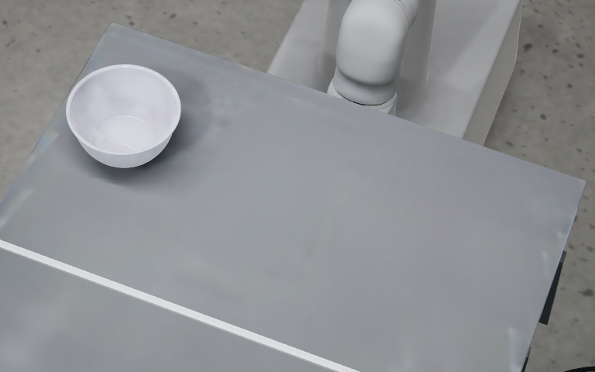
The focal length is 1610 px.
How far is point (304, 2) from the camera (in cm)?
276.2
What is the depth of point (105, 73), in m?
1.832
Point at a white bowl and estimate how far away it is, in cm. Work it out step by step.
Location: (117, 117)
Edges: (86, 150), (161, 75)
Apparent size = sqrt((161 - 86)^2 + (150 - 75)^2) = 106 px
Actual size: about 12.6 cm
Distance from the camera = focal length * actual size / apparent size = 1610 * 12.6 / 106 = 191.4 cm
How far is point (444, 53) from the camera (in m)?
2.713
